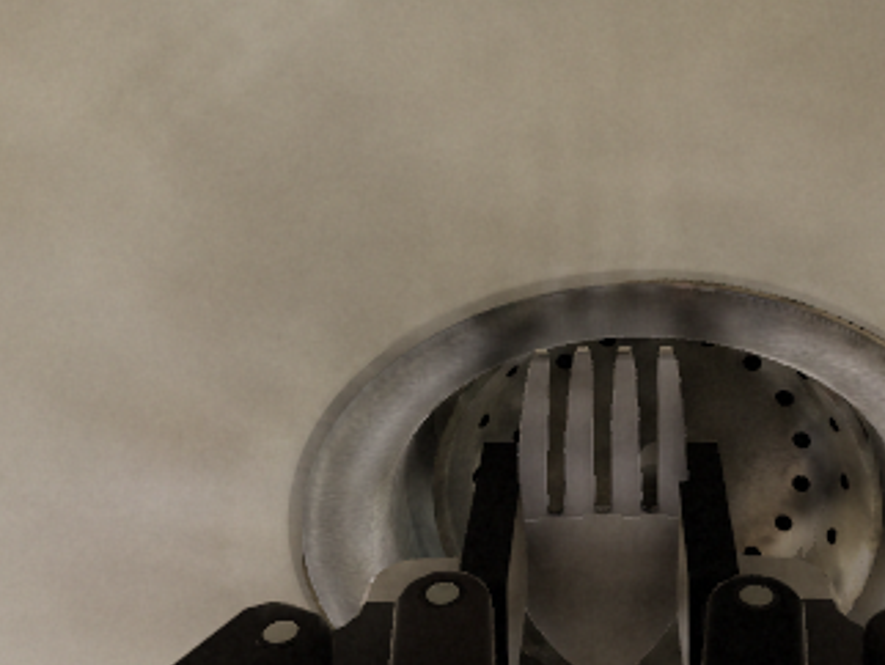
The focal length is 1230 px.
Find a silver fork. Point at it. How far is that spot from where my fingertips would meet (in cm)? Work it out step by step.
Where the fingertips would meet: at (604, 503), depth ≈ 19.6 cm
Silver fork: at (606, 570), depth ≈ 18.9 cm
Ahead = object depth − fingertip depth = 18.9 − 19.6 = -0.7 cm
Right of the fingertips ≈ 0.0 cm
Down from the fingertips ≈ 0.9 cm
Straight-line distance = √(ahead² + right² + down²) = √((-0.7)² + 0.0² + 0.9²) = 1.1 cm
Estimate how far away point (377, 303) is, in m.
0.174
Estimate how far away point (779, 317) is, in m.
0.176
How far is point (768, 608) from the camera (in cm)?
14.7
